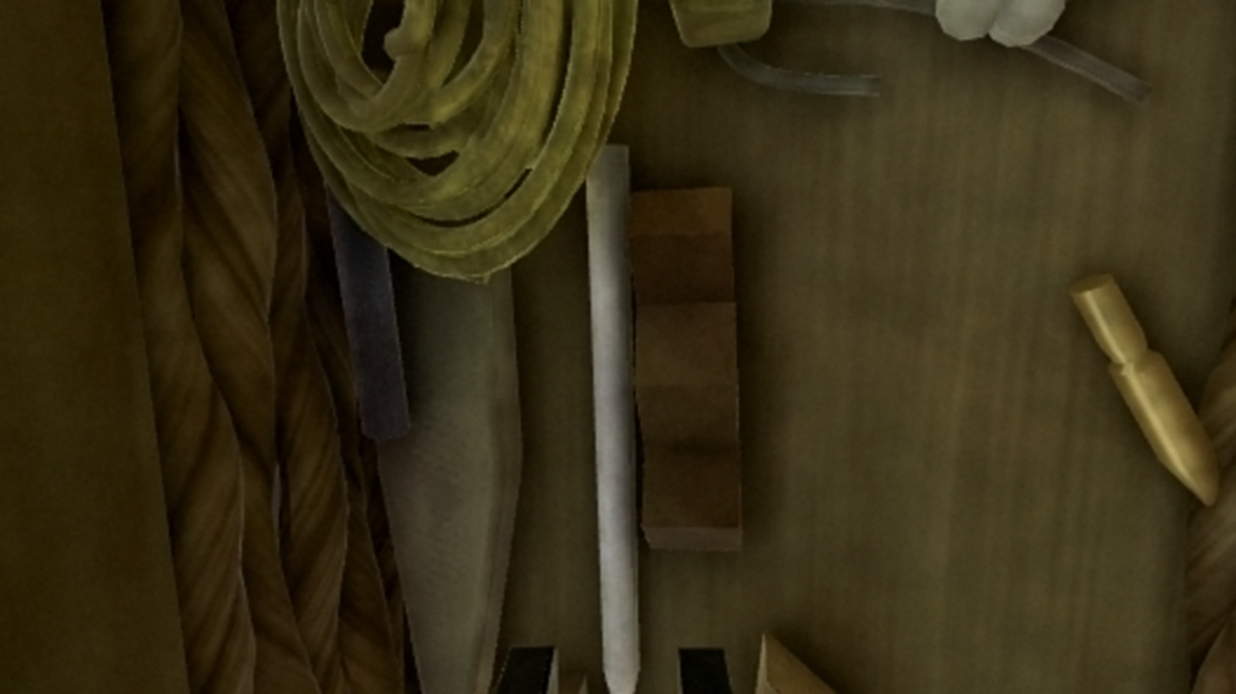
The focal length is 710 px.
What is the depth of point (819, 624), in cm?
15.5
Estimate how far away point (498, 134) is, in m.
0.10
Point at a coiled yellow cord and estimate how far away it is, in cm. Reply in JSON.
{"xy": [524, 85], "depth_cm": 9.4}
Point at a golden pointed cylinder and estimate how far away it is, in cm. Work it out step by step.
Location: (1115, 327)
Opposite edges: (1086, 277), (1214, 502)
Span in pixels = sqrt((1214 - 1086)**2 + (502 - 277)**2) = 259 px
True span ~ 4.8 cm
Depth = focal length * true span / span in pixels = 710 * 4.8 / 259 = 13.2 cm
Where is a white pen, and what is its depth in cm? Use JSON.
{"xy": [622, 660], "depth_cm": 15.6}
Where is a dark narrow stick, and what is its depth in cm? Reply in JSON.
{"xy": [381, 392], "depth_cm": 13.6}
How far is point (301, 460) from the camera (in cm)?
13.1
